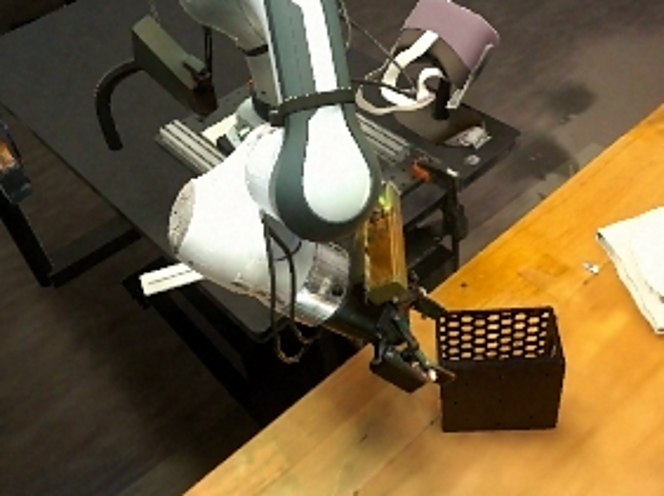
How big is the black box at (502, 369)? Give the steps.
True size ≈ 12.2 cm
Edges: (450, 371), (564, 367)
Size in pixels = √((564 - 450)² + (371 - 367)²) = 114 px
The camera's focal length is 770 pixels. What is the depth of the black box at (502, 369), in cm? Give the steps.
Depth = focal length × true size / size in pixels = 770 × 12.2 / 114 = 82.4 cm
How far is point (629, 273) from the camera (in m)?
1.044
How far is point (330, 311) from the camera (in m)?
0.762
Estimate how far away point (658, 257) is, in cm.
105.1
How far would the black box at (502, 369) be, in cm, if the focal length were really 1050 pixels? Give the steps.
Depth = focal length × true size / size in pixels = 1050 × 12.2 / 114 = 112.4 cm
